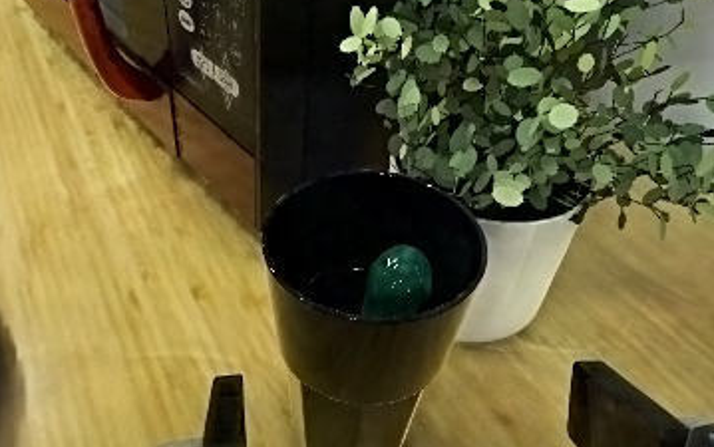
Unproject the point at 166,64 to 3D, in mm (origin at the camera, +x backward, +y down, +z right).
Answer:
(-389, -99, -123)

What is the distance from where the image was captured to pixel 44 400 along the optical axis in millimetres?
298

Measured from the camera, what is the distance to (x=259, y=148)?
332 mm

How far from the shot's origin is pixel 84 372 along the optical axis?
0.313m

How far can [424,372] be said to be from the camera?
22.0 centimetres

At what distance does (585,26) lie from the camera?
248mm

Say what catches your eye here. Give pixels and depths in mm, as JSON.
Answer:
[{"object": "green plant", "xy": [512, 195], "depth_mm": 232}, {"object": "black cup", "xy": [353, 422], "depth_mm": 238}]

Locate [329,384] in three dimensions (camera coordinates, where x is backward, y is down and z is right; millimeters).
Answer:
(-218, 58, -11)

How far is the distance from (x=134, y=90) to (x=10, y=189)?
12.3 centimetres

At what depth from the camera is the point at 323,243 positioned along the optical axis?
0.847 feet

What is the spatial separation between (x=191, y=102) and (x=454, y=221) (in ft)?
0.692

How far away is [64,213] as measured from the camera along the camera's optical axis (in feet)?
1.341

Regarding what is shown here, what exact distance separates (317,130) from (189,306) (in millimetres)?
126

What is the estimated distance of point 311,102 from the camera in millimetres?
335

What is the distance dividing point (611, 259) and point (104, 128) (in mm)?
386
